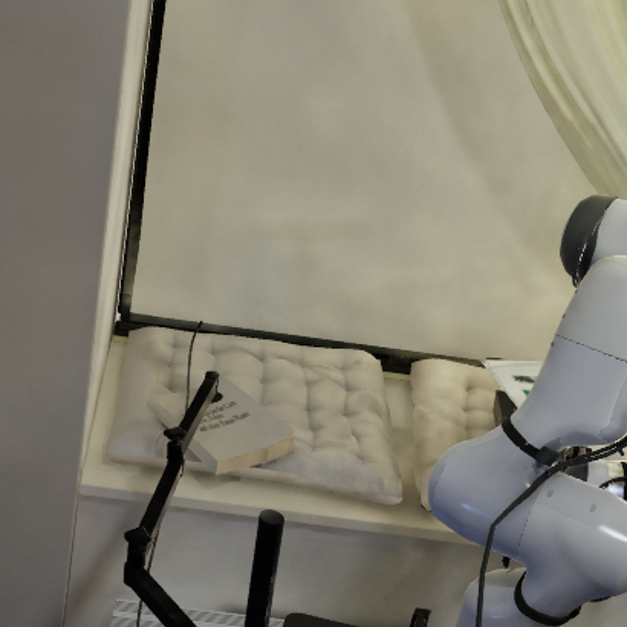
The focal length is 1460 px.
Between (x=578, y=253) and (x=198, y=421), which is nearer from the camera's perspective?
(x=578, y=253)

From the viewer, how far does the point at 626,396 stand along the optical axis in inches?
61.65

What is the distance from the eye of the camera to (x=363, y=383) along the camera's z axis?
2.474 metres

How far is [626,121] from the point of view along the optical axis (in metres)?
2.085

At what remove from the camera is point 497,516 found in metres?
1.582

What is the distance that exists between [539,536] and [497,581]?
117mm

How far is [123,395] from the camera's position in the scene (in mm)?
2345

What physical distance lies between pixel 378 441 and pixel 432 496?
692mm

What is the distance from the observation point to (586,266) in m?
1.659

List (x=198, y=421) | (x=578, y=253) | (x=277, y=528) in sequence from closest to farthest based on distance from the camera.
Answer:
(x=277, y=528)
(x=578, y=253)
(x=198, y=421)

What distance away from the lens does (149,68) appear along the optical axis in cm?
238.8

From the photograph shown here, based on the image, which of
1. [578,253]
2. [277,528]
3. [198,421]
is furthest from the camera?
[198,421]

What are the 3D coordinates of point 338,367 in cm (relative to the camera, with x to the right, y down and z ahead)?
(4.3, 9.4, 252.8)

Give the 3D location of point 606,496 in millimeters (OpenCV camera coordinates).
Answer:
(314, 196, 1574)

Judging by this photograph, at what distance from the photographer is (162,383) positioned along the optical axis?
7.807 feet

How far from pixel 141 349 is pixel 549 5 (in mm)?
894

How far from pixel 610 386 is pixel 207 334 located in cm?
110.2

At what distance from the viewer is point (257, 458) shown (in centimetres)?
219.5

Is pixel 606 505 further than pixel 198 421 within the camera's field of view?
No

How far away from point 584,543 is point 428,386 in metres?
0.964

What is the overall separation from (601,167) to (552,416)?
27.07 inches

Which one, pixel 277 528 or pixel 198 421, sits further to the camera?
pixel 198 421

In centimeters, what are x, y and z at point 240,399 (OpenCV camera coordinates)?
(-11.4, 13.6, 230.0)
